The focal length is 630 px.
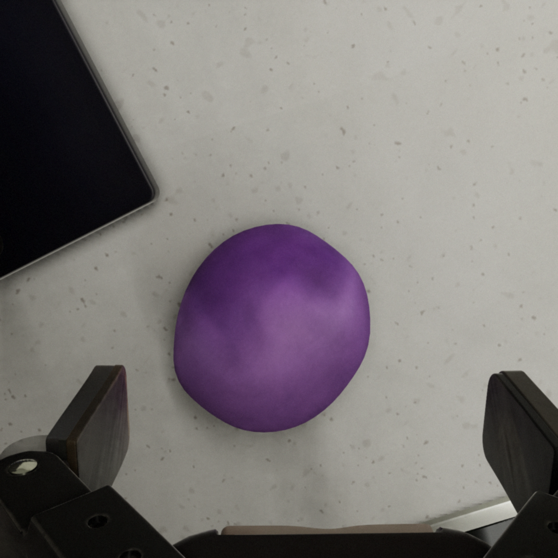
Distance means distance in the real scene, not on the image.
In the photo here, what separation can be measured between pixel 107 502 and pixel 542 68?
263 millimetres

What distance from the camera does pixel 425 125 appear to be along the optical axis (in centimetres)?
27.9

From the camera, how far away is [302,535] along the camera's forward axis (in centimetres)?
8.6

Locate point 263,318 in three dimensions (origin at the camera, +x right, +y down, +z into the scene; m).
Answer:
(-0.006, 0.014, 0.226)

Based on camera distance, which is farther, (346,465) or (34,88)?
(346,465)

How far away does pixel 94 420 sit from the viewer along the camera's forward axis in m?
0.124

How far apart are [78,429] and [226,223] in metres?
0.179

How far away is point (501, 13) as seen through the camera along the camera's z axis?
0.270 m

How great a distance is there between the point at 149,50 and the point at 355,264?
0.132m

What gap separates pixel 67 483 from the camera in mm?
101

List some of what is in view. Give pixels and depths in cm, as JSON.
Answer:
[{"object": "purple toy plum", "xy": [260, 325], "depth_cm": 22.6}]

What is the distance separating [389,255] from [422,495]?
0.121 meters

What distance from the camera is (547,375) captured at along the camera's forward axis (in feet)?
0.976

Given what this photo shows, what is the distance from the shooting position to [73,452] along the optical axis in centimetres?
11.3

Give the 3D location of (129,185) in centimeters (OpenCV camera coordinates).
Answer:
(-6.5, -4.0, 27.1)

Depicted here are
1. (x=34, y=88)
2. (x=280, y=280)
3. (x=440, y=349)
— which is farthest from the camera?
(x=440, y=349)

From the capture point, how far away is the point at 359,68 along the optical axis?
275mm

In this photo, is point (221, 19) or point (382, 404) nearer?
point (221, 19)
